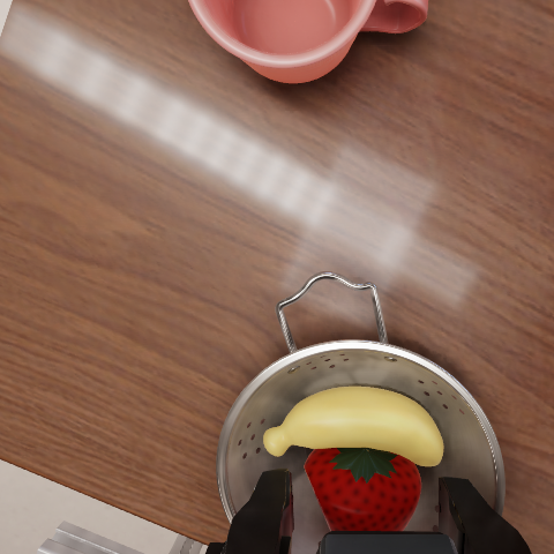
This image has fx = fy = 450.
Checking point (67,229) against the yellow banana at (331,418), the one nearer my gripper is the yellow banana at (331,418).
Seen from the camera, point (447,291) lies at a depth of 0.19 meters.
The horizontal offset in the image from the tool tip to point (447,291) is 0.04 meters to the right.
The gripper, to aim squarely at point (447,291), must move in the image up.
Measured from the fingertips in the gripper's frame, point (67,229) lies 0.12 meters to the left, 0.10 meters up and 0.04 meters forward.
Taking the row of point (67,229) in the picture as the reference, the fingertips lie below it.
